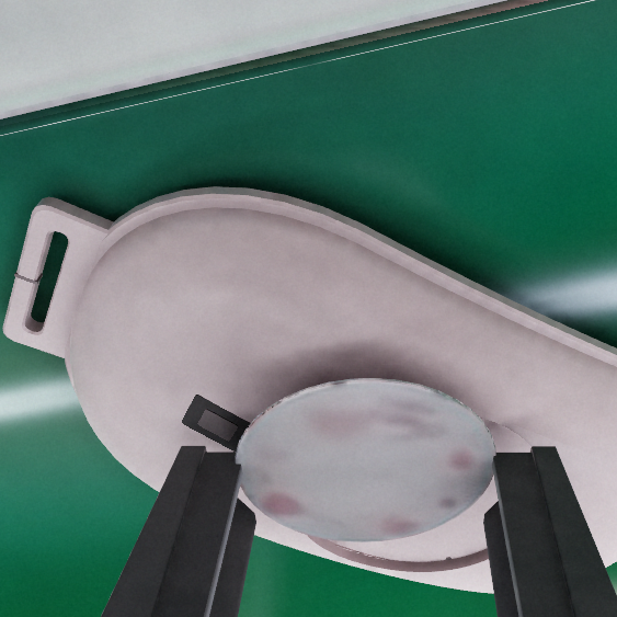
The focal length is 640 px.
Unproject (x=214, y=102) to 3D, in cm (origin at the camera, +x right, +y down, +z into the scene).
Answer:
(-1.7, -3.9, 12.7)

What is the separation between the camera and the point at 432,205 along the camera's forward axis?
0.447 ft

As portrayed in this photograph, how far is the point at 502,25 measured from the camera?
11.4 centimetres

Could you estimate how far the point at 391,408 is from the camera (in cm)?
11.1

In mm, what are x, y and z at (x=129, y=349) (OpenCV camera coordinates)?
(-36, 8, 137)

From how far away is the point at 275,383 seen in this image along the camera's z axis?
0.425 feet

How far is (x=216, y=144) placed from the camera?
0.132 m

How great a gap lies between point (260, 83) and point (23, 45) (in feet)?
0.132

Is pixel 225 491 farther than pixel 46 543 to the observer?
No

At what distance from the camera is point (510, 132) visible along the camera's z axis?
12.5cm

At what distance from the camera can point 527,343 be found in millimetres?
131

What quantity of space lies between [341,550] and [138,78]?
11.8 cm

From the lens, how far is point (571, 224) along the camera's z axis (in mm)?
136

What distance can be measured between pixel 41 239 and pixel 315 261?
0.192 ft

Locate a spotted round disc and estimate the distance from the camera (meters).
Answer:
(393,464), 0.121 meters

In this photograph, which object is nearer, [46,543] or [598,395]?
[598,395]

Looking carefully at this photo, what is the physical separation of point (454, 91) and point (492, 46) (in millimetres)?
10
